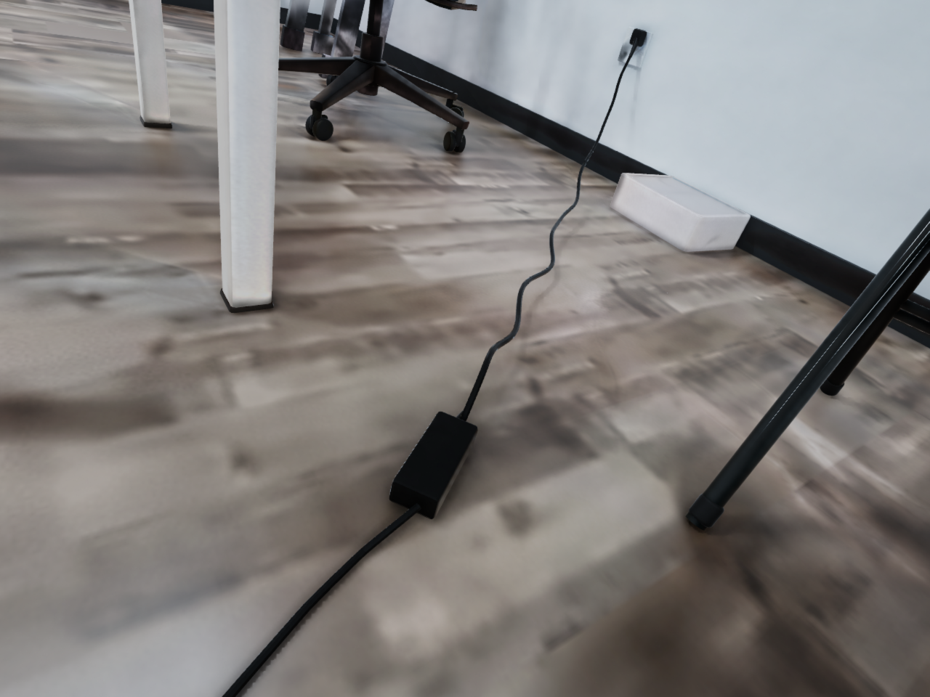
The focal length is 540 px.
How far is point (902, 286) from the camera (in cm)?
68.0
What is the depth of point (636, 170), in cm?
155.2
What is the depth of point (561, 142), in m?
1.766
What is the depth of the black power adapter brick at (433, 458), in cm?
50.9
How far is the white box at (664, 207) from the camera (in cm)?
129.9
